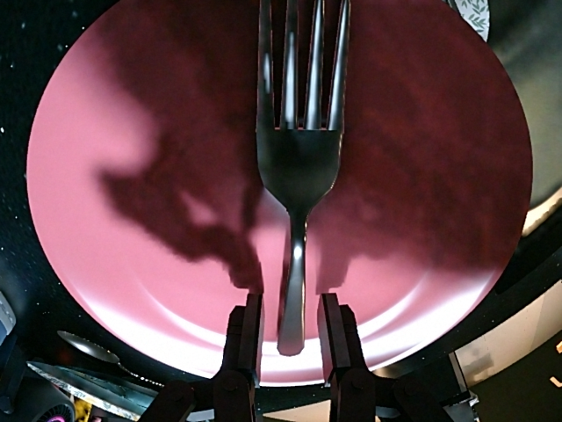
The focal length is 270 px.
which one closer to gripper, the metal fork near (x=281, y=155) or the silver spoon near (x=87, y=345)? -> the metal fork
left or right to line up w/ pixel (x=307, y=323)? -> right
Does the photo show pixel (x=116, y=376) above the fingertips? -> no
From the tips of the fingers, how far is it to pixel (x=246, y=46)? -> 10.5 centimeters
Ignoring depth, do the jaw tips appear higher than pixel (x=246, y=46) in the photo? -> no
